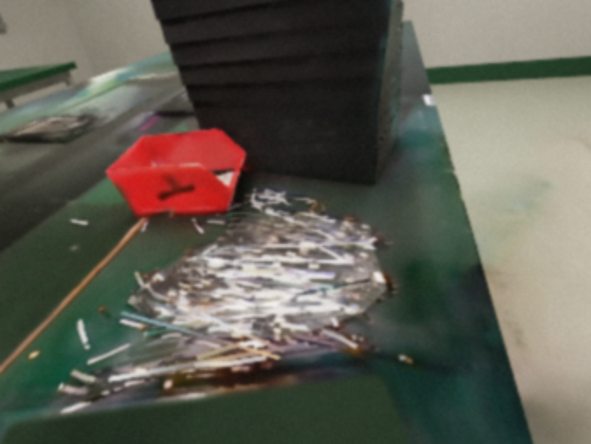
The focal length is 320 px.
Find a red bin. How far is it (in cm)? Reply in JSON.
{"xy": [148, 181], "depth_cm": 35.6}
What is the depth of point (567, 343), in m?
0.921
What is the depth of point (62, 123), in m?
0.789
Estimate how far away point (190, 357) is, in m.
0.231
